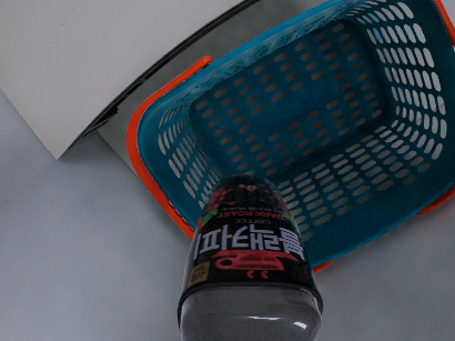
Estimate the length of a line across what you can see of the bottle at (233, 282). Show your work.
Real size ≈ 5.7 cm
Edges: (183, 282), (314, 282)
Apparent size = 314 − 183 = 131 px
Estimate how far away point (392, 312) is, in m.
0.224
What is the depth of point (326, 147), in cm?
44.2
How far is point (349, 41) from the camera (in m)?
0.346
